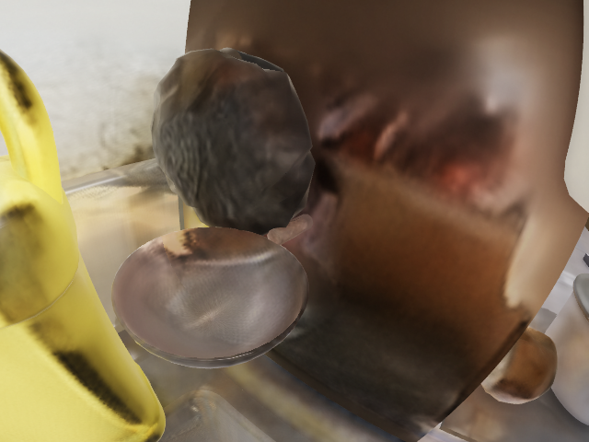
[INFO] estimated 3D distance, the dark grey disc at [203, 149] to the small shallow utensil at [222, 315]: 3.5 inches.
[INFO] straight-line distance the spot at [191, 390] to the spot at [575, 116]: 11.4 inches.
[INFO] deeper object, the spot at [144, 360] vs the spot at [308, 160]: The spot at [144, 360].
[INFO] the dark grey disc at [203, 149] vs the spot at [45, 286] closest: The spot at [45, 286].
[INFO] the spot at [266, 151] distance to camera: 5.0 inches.
